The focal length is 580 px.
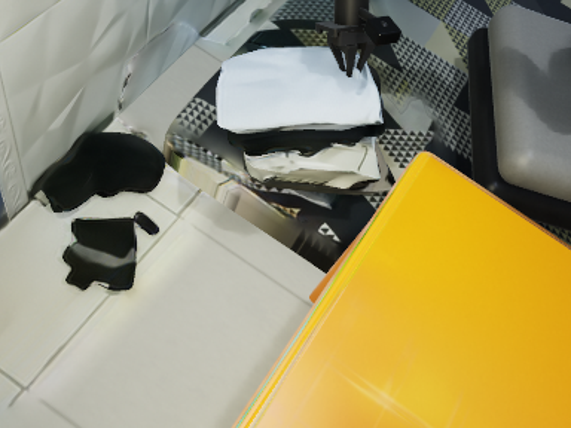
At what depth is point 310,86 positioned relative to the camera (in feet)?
3.148

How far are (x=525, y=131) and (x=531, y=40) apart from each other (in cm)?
26.6

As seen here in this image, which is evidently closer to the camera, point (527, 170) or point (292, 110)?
point (292, 110)

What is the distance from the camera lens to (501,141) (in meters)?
1.098

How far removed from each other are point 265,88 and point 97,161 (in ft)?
1.116

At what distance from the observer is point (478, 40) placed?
133.1 centimetres

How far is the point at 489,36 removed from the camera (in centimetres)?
128.6

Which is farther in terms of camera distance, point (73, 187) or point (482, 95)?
point (482, 95)

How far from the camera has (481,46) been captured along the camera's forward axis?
131.5cm

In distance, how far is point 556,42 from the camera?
1238 mm

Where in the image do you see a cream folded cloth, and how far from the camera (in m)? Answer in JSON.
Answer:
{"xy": [357, 167], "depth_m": 0.991}

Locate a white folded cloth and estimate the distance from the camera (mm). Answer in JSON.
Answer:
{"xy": [301, 75], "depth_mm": 976}

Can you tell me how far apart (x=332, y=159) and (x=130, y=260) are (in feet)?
1.305

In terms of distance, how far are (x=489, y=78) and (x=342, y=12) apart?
488mm

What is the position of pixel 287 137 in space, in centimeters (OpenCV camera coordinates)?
(0.3, -12.8, 96.8)

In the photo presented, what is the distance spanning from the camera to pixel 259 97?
95.5 centimetres

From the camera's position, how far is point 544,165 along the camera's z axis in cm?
104.4

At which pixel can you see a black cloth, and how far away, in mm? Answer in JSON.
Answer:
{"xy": [284, 143], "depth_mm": 964}

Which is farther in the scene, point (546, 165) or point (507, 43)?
point (507, 43)

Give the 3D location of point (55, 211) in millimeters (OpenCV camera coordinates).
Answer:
(-417, -4, 1040)
